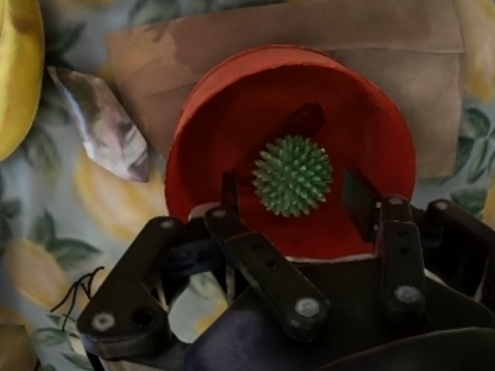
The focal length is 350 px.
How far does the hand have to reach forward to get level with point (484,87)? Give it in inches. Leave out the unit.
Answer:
2.1
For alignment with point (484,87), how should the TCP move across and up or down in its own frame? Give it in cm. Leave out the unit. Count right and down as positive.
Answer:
[+15.8, -5.0]
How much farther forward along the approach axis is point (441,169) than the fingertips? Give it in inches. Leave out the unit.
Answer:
1.5
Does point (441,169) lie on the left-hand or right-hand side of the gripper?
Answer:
right
